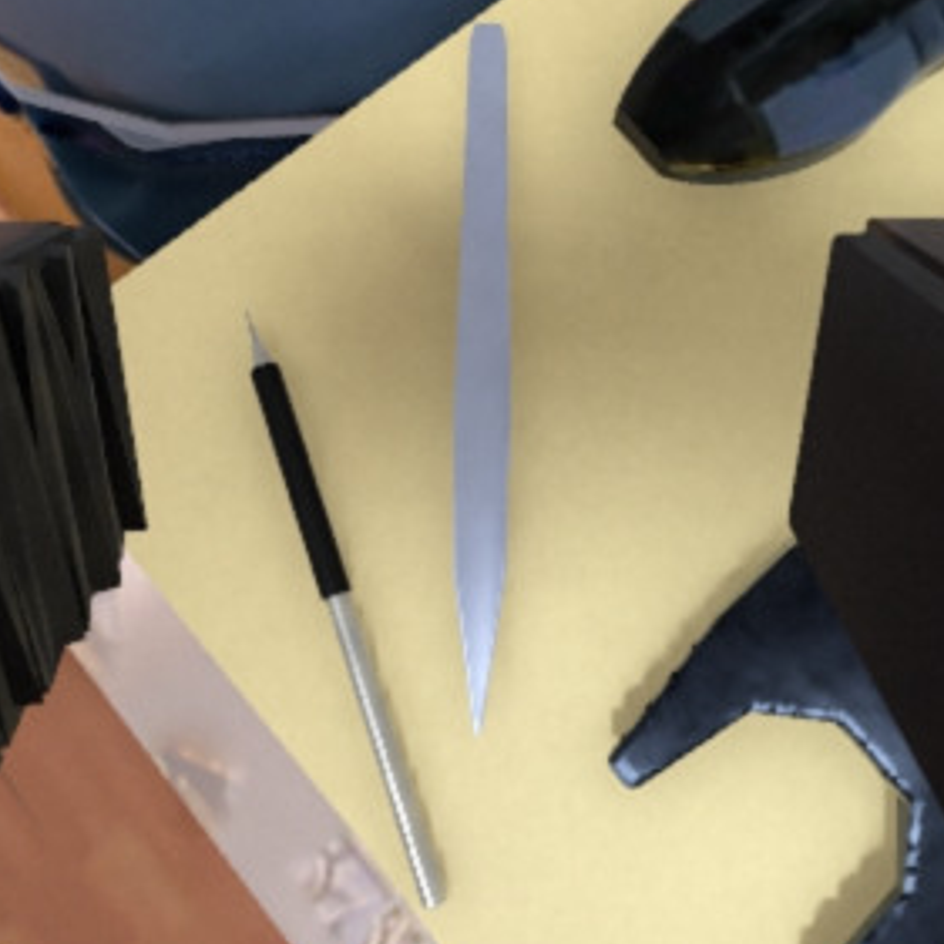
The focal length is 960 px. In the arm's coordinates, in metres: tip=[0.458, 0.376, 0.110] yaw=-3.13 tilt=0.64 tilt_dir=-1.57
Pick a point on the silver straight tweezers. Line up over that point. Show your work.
Silver straight tweezers: pixel (485, 82)
Spot straight below the gripper: (477, 525)
Error right in the picture ≈ 0.002 m
Error up in the picture ≈ 0.099 m
Picture right, in the arm's axes = (cos(yaw), sin(yaw)) = (cos(-3.13), sin(-3.13)) = (-1.000, -0.012)
Picture up, in the arm's axes = (-sin(yaw), cos(yaw)) = (0.012, -1.000)
Move = error right · picture right + error up · picture up = 0.002 · (-1.000, -0.012) + 0.099 · (0.012, -1.000) = (-0.001, -0.099) m
Target = tip + move = (0.458, 0.376) + (-0.001, -0.099) = (0.457, 0.277) m
Length of the move = √((-0.001)² + (-0.099)²) = 0.099 m
Lined up before the move (within 0.02 m)? 0.099 ≥ 0.02, so no
